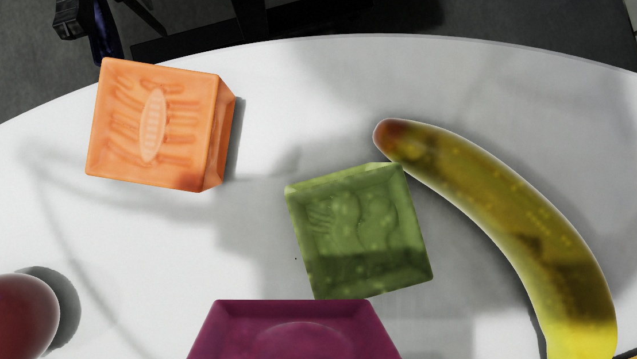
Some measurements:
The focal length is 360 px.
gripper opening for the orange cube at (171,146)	7.3 cm
